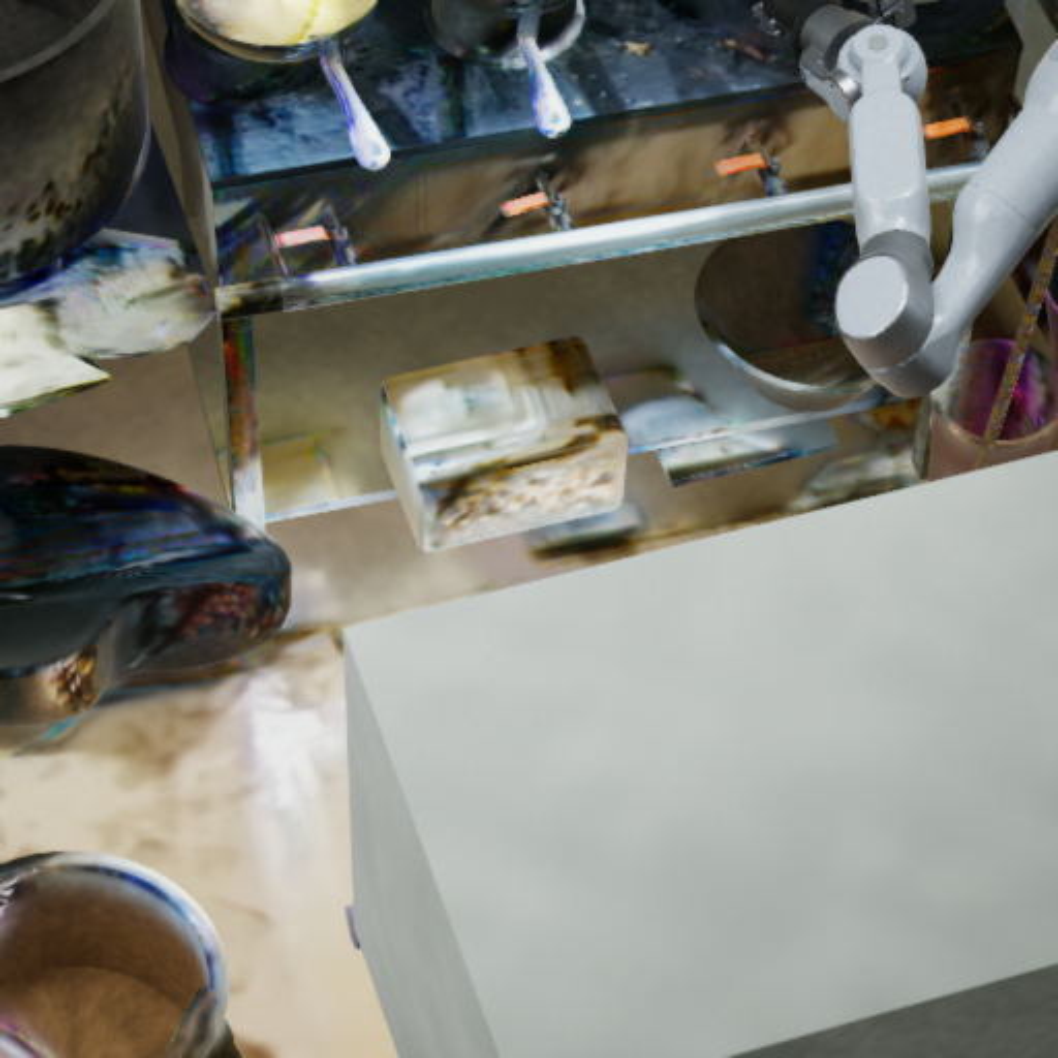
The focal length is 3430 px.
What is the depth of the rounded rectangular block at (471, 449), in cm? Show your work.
Physical size ≈ 29.6 cm
Opposite edges: (388, 469), (617, 417)
Size in the image = √((617 - 388)² + (469 - 417)²) = 235 px
Depth = focal length · physical size / size in the image = 3430 · 29.6 / 235 = 432.0 cm
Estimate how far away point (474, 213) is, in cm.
393.8
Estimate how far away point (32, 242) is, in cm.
377.1
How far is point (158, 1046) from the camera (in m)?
3.86
